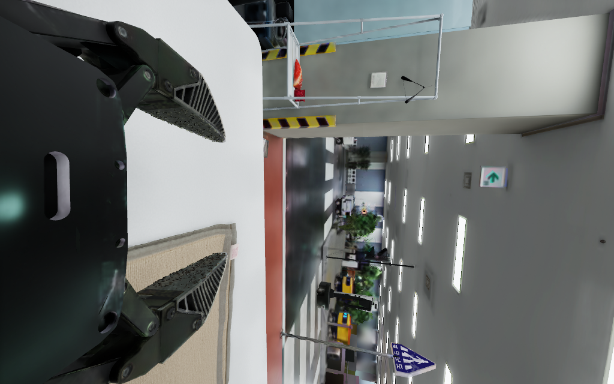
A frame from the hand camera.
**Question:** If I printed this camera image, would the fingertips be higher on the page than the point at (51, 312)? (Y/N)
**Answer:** Y

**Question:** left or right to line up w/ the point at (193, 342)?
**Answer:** left

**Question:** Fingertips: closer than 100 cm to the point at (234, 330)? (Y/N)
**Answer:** Y

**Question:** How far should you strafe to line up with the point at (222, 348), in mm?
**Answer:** left 123 mm

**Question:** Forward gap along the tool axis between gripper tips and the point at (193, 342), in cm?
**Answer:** 13.0 cm

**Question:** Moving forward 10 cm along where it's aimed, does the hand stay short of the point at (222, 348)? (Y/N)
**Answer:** Y

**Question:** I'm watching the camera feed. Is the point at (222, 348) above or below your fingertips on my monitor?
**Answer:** below

